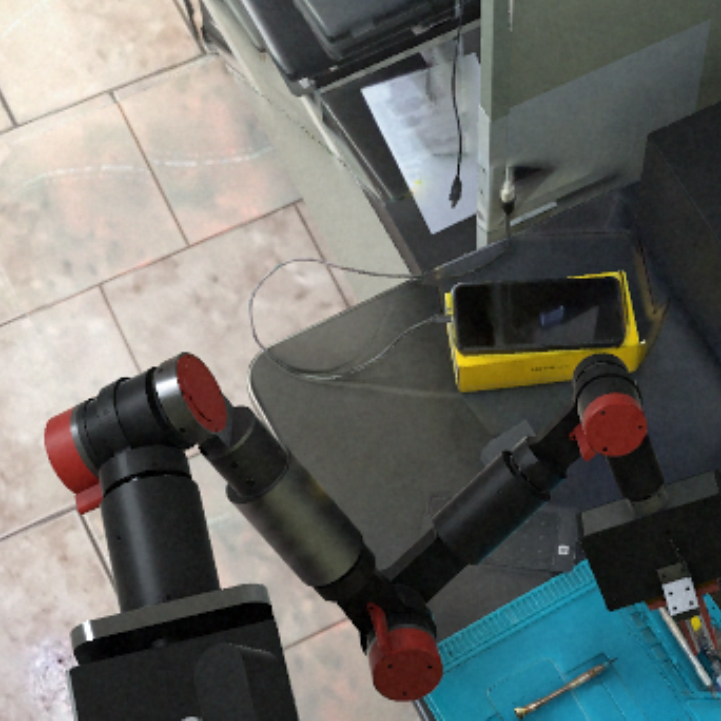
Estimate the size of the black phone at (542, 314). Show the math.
True size ≈ 20.4 cm
Edge pixels: (432, 320), (623, 311)
Size in pixels = √((623 − 432)² + (320 − 311)²) = 191 px
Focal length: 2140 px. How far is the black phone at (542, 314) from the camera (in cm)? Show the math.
Depth = focal length × true size ÷ size in pixels = 2140 × 20.4 ÷ 191 = 228.6 cm
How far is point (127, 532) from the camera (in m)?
1.69
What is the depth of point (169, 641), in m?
1.64
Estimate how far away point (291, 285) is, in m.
3.19
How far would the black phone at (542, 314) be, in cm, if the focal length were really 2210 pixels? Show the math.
Depth = focal length × true size ÷ size in pixels = 2210 × 20.4 ÷ 191 = 236.0 cm
